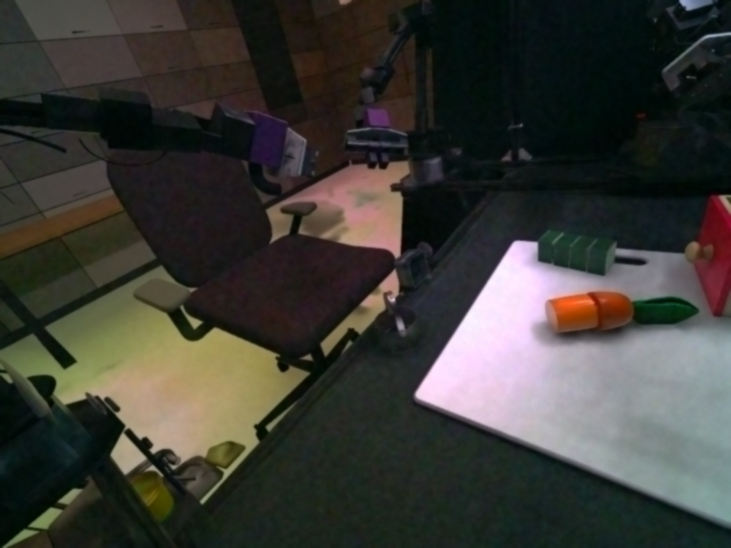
**Would the orange toy carrot @ x=612, y=311 be more than 20 inches from the camera in this shot?**
No

**Let me know whether pixel x=642, y=104 is farther from the camera than 52 inches.**
No

**Estimate depth: pixel x=366, y=399. Roughly is fine. Say it as you would aloud.**
Fifteen inches

**Depth reading at the green block @ x=561, y=248? Roughly is fine. Say it as you would aloud.**
Nineteen inches

**Quick sanity check: pixel x=247, y=236 more than 120 inches out from the camera?**
No

**Guess how far the round metal cutter @ x=404, y=336 is from the lens. Roughly is fine. Say it as you would aloud.**
Sixteen inches

**I'd like to know how much farther pixel x=511, y=9 is than pixel x=646, y=326 from where the camera is. Roughly is fine. Say it as you would aloud.**
Sixteen inches

**From the green block @ x=561, y=248, how far is the orange toy carrot @ x=612, y=311? Roughly is fine. Say it as you would aloud.**
Six inches

